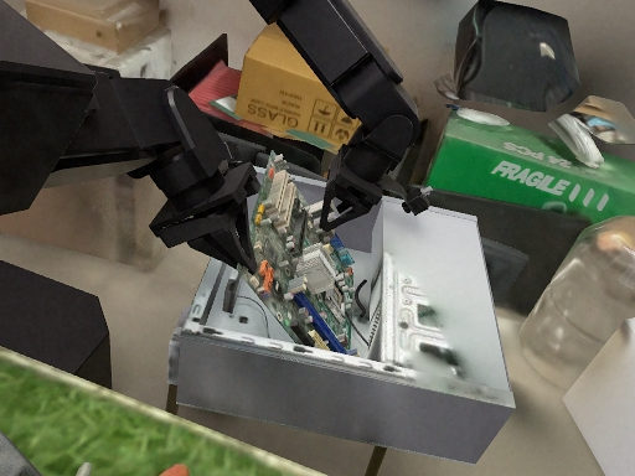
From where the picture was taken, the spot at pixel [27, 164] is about 0.299m away.
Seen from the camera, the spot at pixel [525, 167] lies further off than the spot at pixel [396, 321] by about 0.720m.
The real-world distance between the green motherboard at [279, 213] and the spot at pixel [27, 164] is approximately 0.382m.
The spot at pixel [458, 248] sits 0.791m from the camera.
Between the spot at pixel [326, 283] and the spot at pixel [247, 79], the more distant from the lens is the spot at pixel [247, 79].
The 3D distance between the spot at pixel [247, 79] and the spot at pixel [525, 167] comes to 0.726m.
